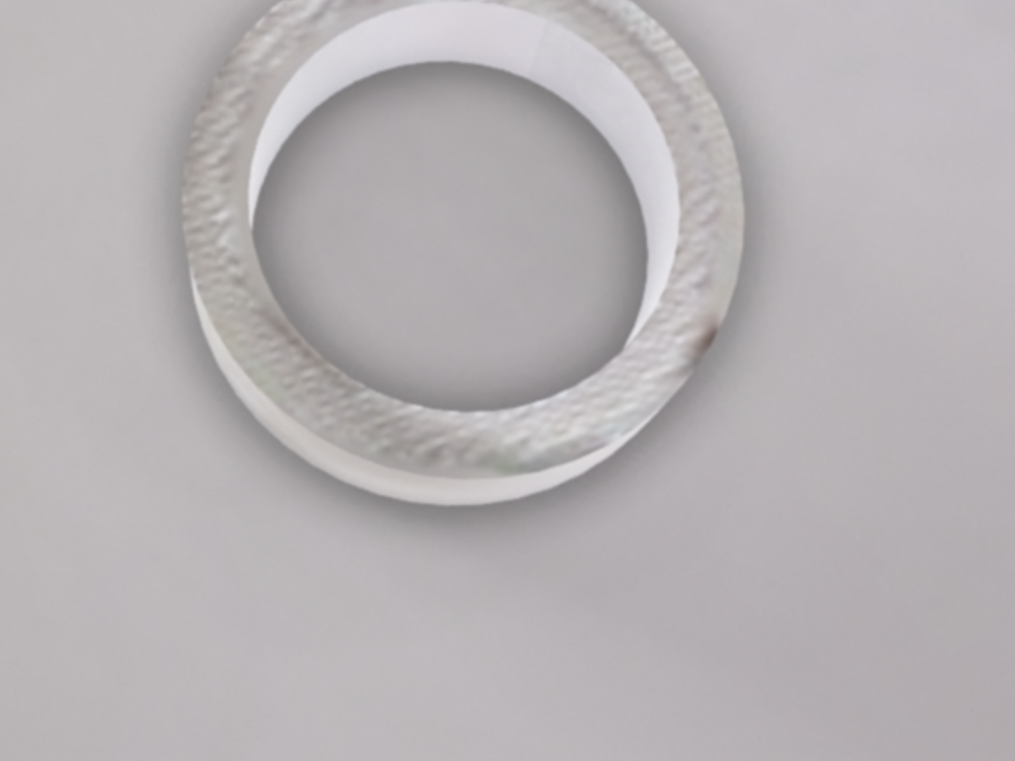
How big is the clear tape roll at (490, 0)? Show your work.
Real size ≈ 5.1 cm
Edges: (255, 418), (654, 20)
Apparent size = √((654 − 255)² + (418 − 20)²) = 564 px
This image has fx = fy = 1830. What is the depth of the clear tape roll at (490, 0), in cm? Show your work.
Distance = focal length × real size ÷ apparent size = 1830 × 5.1 ÷ 564 = 16.5 cm
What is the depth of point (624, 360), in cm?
15.7
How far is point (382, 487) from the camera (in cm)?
16.3
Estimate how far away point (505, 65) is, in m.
0.178
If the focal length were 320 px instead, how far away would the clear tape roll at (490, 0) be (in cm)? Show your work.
Distance = focal length × real size ÷ apparent size = 320 × 5.1 ÷ 564 = 2.9 cm
